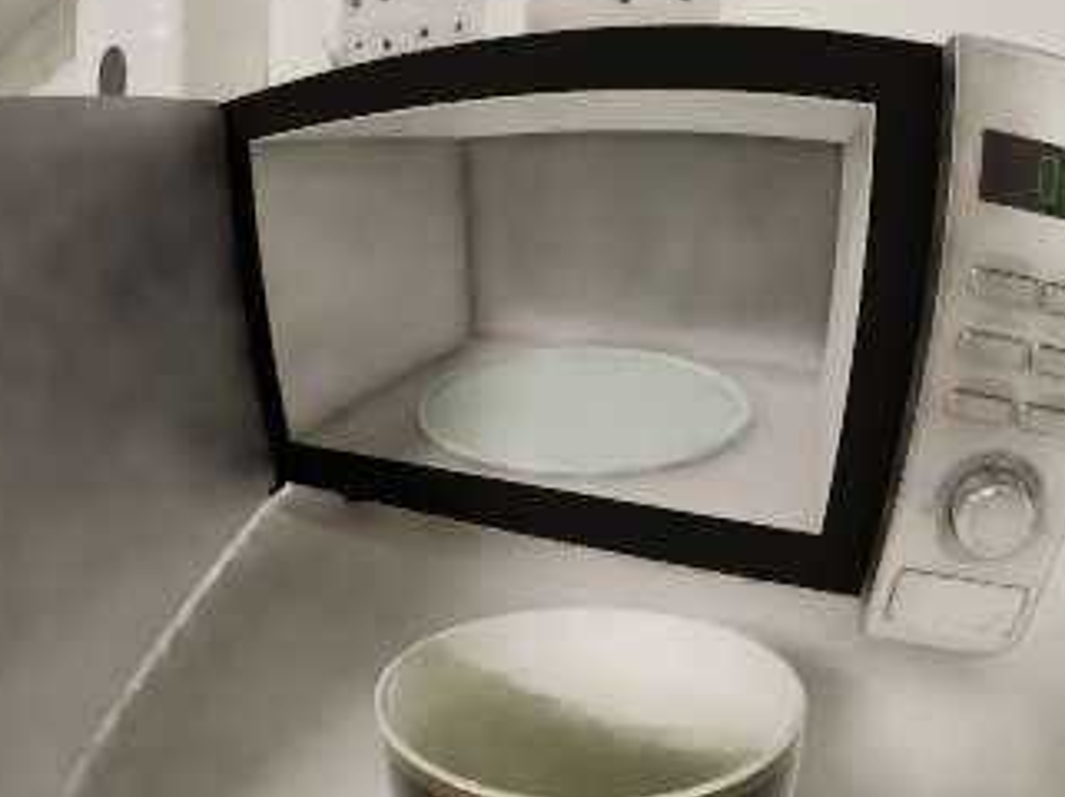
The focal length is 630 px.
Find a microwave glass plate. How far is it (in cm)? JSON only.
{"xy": [625, 426], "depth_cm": 35.5}
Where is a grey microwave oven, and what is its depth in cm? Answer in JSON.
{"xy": [160, 333], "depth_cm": 24.3}
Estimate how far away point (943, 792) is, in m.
0.194
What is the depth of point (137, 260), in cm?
21.9
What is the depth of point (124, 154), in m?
0.195
